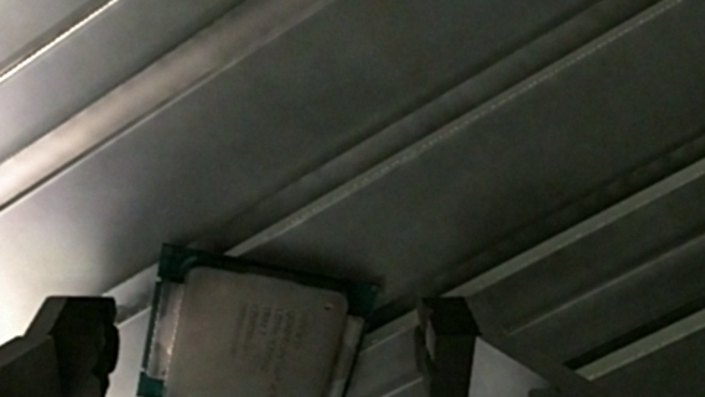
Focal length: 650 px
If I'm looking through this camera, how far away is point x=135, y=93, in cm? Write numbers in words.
Fourteen centimetres
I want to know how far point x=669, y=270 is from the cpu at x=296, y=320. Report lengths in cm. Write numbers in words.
Nine centimetres
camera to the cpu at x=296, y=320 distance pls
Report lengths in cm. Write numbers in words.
Sixteen centimetres
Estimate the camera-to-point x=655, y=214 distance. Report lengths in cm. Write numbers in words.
Sixteen centimetres
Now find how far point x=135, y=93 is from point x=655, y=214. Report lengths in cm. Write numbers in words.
Twelve centimetres
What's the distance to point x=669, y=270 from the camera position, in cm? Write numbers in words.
Seventeen centimetres
